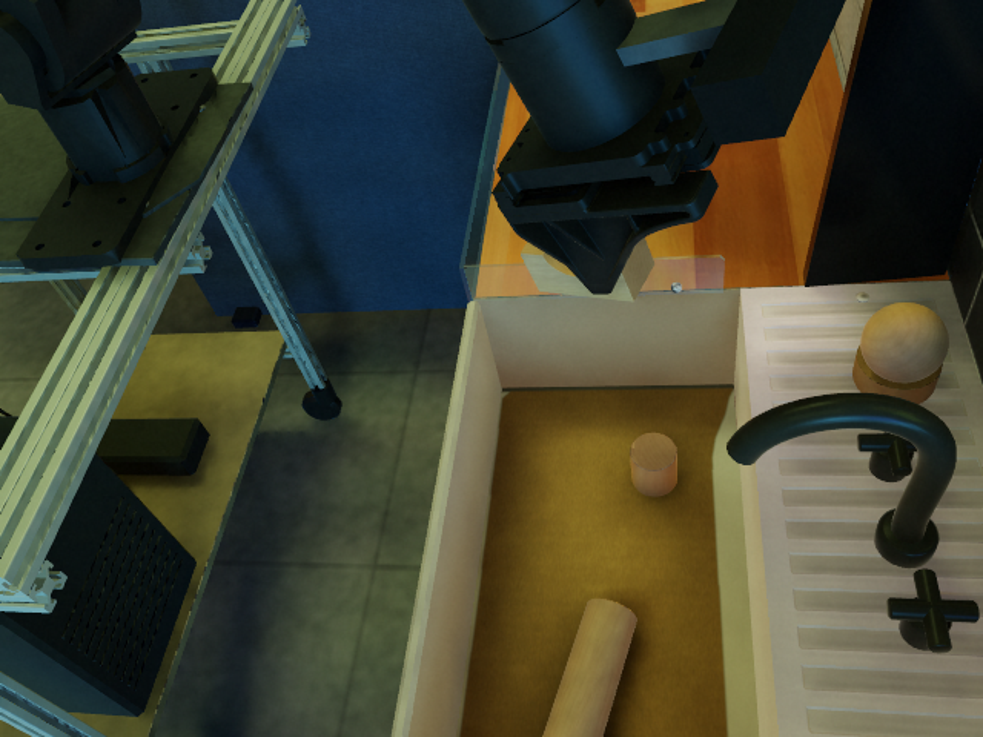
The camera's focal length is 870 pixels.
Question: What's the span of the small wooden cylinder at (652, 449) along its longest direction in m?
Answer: around 0.041 m

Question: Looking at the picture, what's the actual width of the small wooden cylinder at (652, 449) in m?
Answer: around 0.027 m

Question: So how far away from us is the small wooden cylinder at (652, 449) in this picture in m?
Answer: around 0.531 m

